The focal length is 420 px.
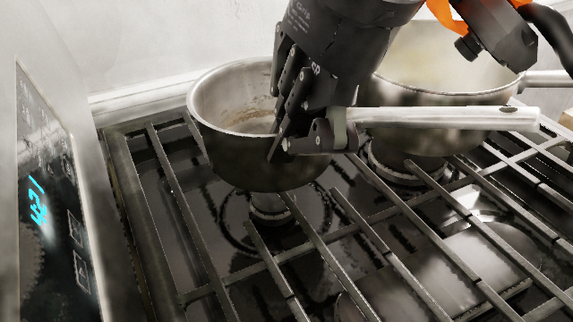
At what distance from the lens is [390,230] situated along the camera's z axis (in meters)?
0.49

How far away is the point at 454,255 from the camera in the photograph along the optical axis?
0.39 meters

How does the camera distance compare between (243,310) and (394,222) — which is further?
(394,222)

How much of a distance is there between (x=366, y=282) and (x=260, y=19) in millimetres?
458

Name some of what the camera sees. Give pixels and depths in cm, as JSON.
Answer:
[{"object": "stove grate", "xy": [542, 310], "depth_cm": 34.6}]

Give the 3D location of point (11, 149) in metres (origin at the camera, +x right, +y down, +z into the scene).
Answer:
(-0.114, -0.005, 0.173)

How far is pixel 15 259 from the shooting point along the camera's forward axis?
13.3 centimetres

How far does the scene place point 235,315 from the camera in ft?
1.14

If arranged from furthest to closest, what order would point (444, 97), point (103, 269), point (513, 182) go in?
point (513, 182) → point (444, 97) → point (103, 269)

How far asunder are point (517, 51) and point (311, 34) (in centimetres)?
11.7

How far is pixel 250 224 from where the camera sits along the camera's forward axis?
1.394ft

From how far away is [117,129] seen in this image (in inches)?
21.87

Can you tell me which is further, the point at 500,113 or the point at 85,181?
the point at 500,113

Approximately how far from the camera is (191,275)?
1.410 ft

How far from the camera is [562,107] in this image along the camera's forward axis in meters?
1.29

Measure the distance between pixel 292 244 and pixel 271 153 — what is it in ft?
0.53

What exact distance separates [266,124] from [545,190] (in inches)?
12.46

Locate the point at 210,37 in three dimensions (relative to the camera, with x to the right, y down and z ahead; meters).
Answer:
(-0.119, -0.196, 0.660)
